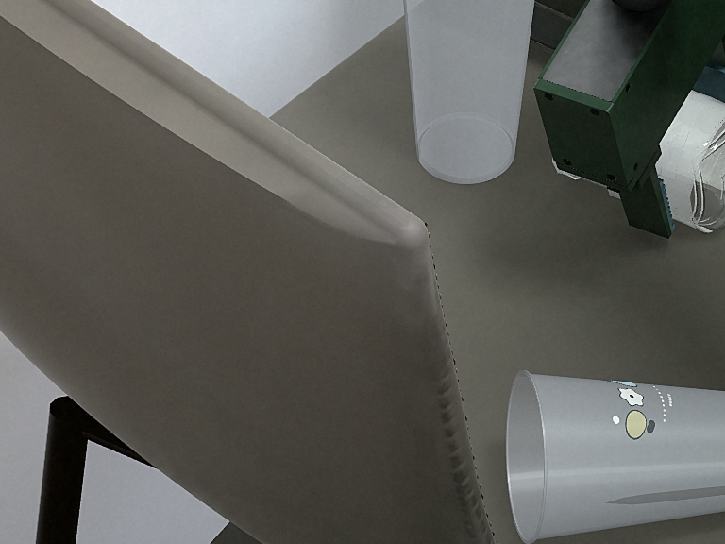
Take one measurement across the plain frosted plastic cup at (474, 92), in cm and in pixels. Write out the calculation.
True size ≈ 5.9 cm
Opposite edges: (411, 92), (522, 92)
Size in the image = 522 - 411 = 111 px
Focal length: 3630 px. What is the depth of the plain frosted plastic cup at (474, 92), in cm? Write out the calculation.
Depth = focal length * true size / size in the image = 3630 * 5.9 / 111 = 192.9 cm
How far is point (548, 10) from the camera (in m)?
2.030
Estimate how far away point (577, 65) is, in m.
1.781
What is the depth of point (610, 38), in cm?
178.6
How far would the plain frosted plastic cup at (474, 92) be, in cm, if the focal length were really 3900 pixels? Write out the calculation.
Depth = focal length * true size / size in the image = 3900 * 5.9 / 111 = 207.3 cm
